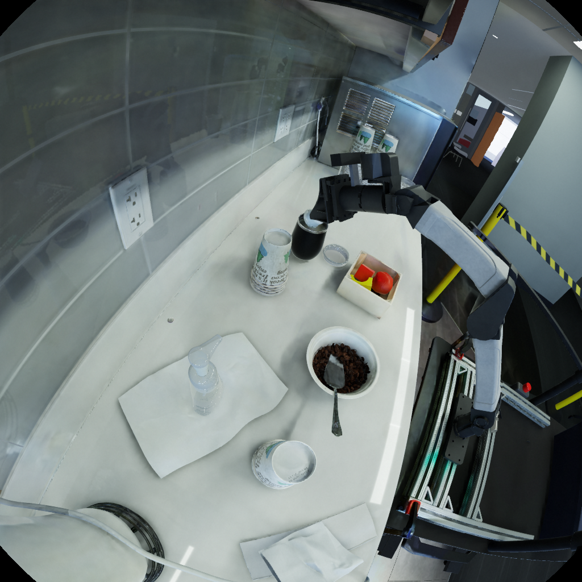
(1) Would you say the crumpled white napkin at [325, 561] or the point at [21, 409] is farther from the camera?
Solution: crumpled white napkin at [325, 561]
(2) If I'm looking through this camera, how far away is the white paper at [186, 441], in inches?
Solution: 15.0
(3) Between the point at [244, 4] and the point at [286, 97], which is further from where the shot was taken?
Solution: point at [286, 97]
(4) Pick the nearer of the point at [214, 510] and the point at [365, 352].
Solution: point at [214, 510]
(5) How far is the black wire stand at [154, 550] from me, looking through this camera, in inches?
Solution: 9.2
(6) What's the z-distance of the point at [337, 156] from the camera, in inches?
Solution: 18.1
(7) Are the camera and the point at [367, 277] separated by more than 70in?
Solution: nope
